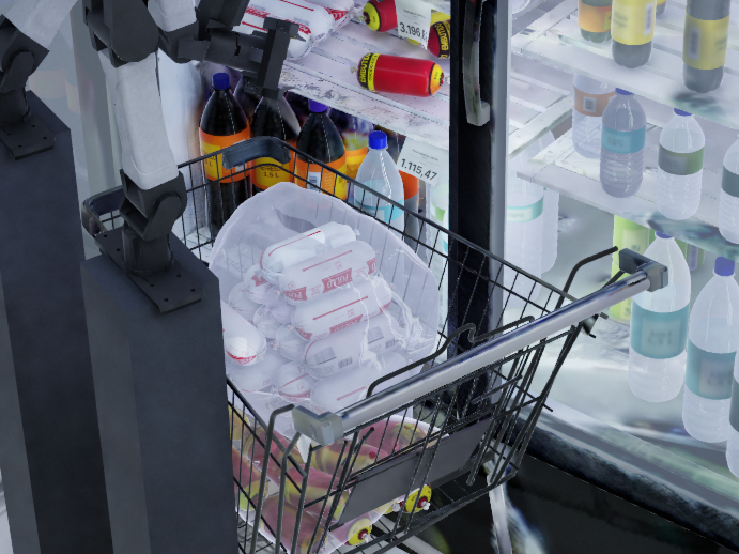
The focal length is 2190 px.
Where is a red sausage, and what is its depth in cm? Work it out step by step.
Pixel: (403, 72)
Edges: (397, 93), (402, 56)
Size in the image = sqrt((402 - 397)^2 + (93 - 56)^2) = 37 px
Real size ≈ 6.1 cm
Depth = focal length * real size / size in the image = 2190 * 6.1 / 37 = 361.1 cm
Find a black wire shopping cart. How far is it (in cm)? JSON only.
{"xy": [410, 388], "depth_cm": 281.4}
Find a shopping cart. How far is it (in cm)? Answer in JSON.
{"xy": [424, 463], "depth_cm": 320.4}
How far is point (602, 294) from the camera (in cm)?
296.8
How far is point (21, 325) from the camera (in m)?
3.406
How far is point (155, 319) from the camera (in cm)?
292.4
